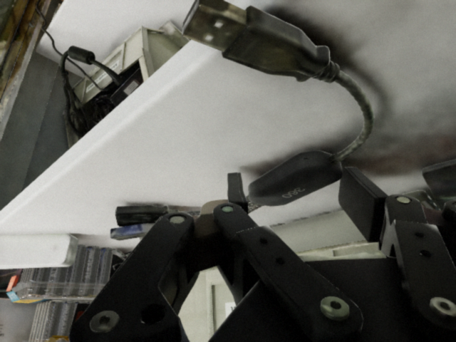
- Along the direction of approach, how far does the small white box seen at x=33, y=251 lie ahead of the tips?
- 68 millimetres
- Is pixel x=55, y=142 within a radius of 200 millimetres around the gripper fingertips?
- no
- Align with the small white box seen at x=33, y=251: left or right?
- left
- Relative distance to fingertips: is pixel x=87, y=187 or pixel x=18, y=83 closer?
- pixel x=87, y=187
- How far should the fingers shift up or down, in the wrist frame, to be in line with the small white box seen at x=33, y=251?
- 92 millimetres down
